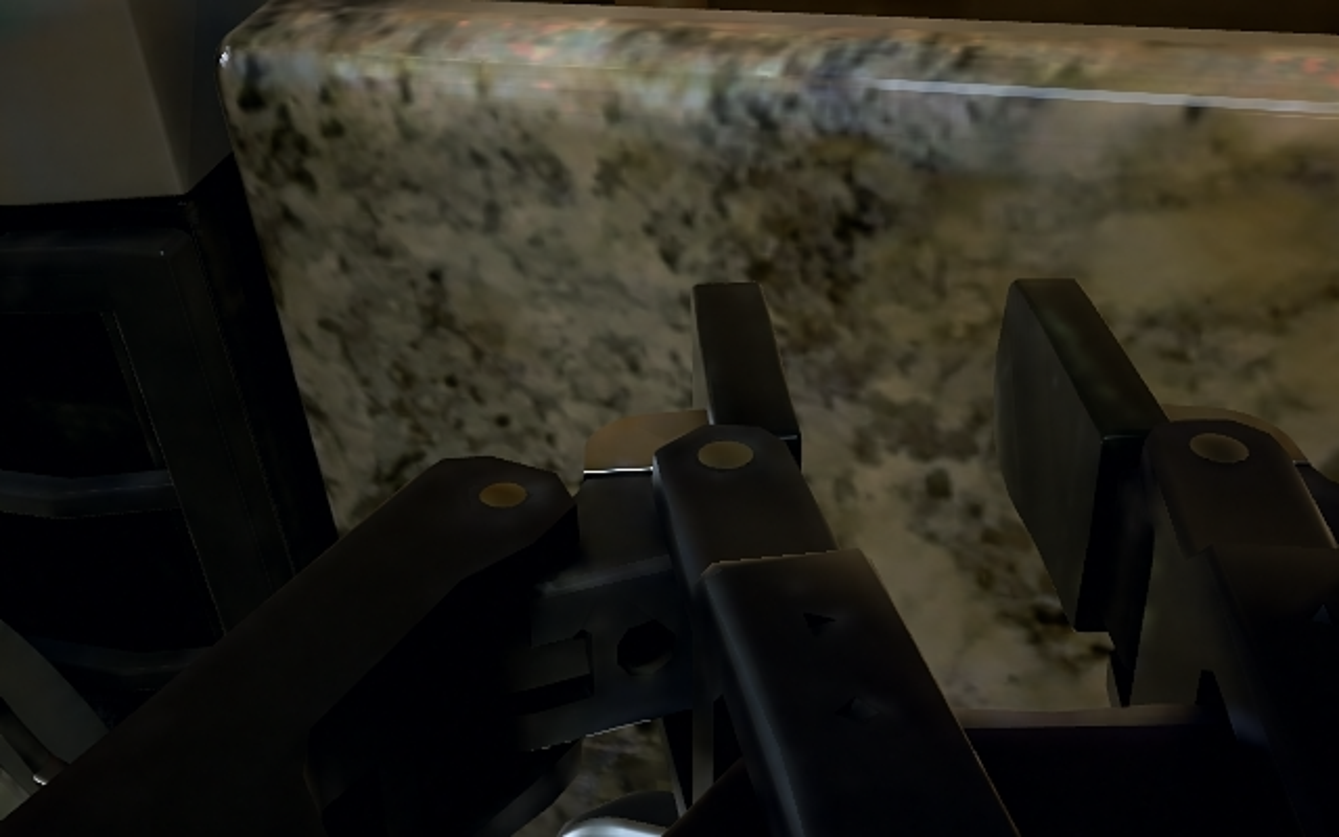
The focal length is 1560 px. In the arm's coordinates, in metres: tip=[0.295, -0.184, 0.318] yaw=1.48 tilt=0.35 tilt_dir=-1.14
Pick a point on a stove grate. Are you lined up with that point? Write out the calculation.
Stove grate: pixel (189, 411)
Spot straight below the gripper: above the image
Error right in the image: about -0.167 m
Error up in the image: about -0.116 m
Image right, in the arm's axes = (cos(yaw), sin(yaw)) = (cos(1.48), sin(1.48)) = (0.091, 0.996)
Image up, in the arm's axes = (-sin(yaw), cos(yaw)) = (-0.996, 0.091)
Move = error right * image right + error up * image up = -0.167 * (0.091, 0.996) + (-0.116) * (-0.996, 0.091) = (0.100, -0.177) m
New position = tip + move = (0.295, -0.184) + (0.100, -0.177) = (0.395, -0.361) m
Distance to move = sqrt(0.100^2 + (-0.177)^2) = 0.203 m
Lined up (within 0.02 m)? 0.203 >= 0.02, so no
